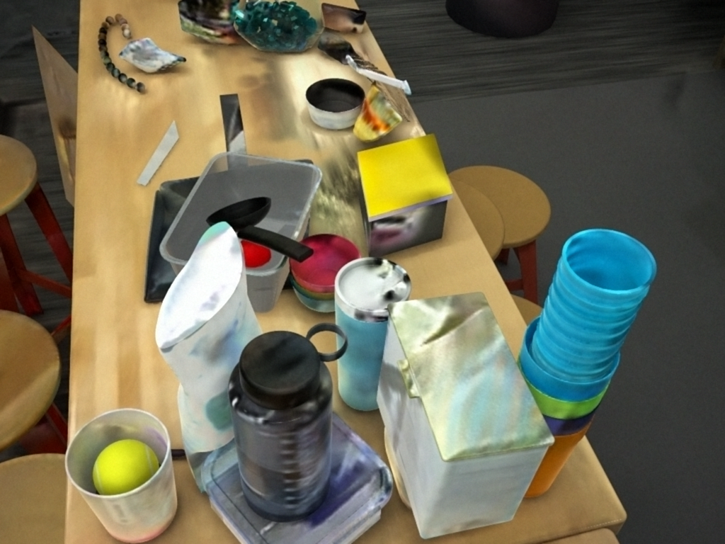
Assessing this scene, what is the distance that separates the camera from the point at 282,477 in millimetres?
671

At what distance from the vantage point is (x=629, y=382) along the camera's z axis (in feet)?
7.214

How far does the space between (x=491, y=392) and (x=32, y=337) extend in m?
0.968

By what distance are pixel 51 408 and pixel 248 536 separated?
41.09 inches

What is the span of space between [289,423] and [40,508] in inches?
28.07

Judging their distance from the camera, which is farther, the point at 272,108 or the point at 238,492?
the point at 272,108

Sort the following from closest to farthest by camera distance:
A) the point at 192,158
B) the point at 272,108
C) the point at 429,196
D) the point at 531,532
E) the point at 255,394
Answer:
the point at 255,394 → the point at 531,532 → the point at 429,196 → the point at 192,158 → the point at 272,108

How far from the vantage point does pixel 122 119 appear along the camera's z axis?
1.336 metres

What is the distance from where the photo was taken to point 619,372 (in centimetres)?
222.3

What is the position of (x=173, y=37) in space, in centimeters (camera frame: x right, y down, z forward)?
(-39.2, -48.6, 155.2)

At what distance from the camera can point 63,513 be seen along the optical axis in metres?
1.132

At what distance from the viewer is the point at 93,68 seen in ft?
4.773

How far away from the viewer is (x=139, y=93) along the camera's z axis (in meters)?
1.397

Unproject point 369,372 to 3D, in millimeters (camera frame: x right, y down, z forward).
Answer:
(8, 114, 850)

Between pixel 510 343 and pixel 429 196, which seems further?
pixel 429 196

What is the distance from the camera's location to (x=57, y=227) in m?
1.841

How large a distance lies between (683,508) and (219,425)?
162.6 centimetres
